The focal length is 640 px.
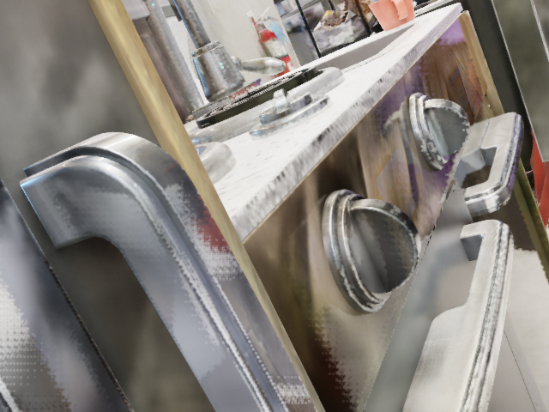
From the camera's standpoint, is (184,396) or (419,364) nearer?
(184,396)

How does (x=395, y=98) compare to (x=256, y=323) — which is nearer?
(x=256, y=323)

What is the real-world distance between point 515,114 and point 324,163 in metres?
0.472

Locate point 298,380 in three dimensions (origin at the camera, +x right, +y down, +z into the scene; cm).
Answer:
(0.6, 4.2, 15.4)

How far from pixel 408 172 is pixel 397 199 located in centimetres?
3.8

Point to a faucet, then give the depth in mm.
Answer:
[182,10], 702 mm

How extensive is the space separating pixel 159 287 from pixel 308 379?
0.097 metres

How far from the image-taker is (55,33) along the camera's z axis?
16.9cm

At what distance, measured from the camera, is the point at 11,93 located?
0.499 feet

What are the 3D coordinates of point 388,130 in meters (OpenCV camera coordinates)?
(0.068, -0.045, 0.380)

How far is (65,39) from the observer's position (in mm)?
172

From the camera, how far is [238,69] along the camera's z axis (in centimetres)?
72.0

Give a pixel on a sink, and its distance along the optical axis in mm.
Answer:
(371, 51), 762 mm

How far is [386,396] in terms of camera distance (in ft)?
0.935

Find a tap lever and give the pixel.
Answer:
(253, 68)

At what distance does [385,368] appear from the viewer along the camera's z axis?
0.292m

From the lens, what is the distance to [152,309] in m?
0.172

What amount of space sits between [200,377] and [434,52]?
0.459m

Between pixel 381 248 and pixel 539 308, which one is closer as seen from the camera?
pixel 381 248

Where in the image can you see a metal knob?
[439, 124]

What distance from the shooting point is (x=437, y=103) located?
43.1 centimetres
